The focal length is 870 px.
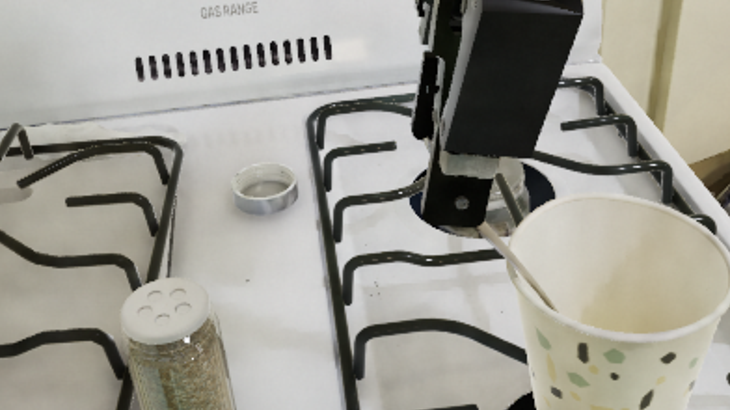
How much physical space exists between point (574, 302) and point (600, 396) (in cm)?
7.1

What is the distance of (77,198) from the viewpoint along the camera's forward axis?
0.513 m

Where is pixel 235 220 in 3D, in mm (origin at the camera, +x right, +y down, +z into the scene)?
(-86, 10, 576)

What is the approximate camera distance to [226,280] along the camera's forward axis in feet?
1.731

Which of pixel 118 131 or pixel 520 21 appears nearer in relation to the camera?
pixel 520 21

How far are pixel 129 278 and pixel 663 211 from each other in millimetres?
276

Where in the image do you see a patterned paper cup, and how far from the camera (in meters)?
(593, 362), 0.350 meters

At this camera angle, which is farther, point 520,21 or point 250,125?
point 250,125

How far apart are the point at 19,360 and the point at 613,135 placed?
0.438 metres

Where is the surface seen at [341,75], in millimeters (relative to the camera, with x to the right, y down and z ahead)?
(-19, -106, 705)

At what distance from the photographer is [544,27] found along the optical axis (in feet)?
0.736

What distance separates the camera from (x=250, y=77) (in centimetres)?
69.6

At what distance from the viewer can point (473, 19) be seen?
227 millimetres

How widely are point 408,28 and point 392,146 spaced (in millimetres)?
152

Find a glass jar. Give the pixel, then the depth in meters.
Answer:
[174, 381], 0.372 meters

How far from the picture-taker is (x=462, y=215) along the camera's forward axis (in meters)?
0.307

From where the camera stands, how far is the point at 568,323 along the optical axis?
33.8 cm

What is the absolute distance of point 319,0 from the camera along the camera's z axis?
0.687 m

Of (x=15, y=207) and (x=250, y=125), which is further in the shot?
(x=250, y=125)
